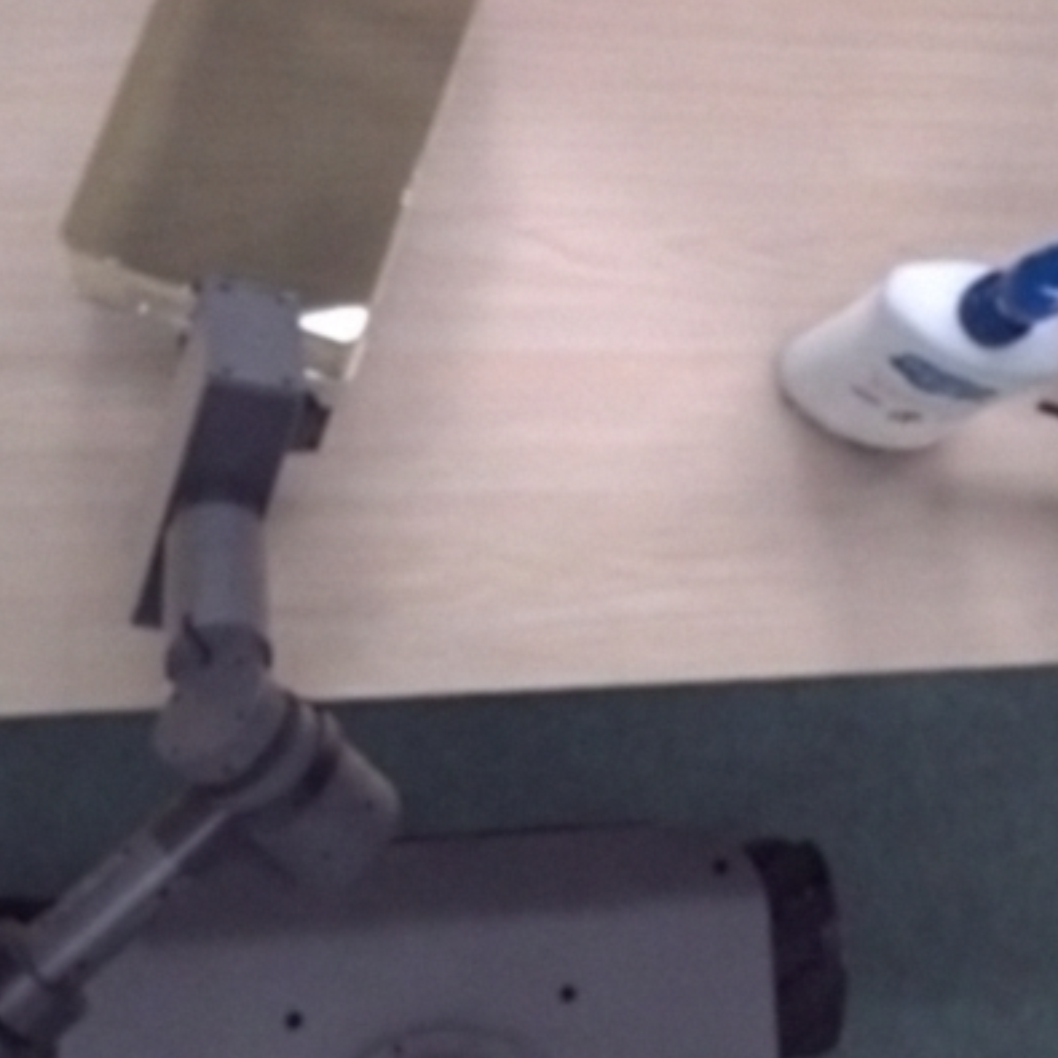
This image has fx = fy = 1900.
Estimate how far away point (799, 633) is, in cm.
108.7
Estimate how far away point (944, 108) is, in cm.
116.9
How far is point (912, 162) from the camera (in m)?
1.157
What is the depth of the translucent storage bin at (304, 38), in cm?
90.5
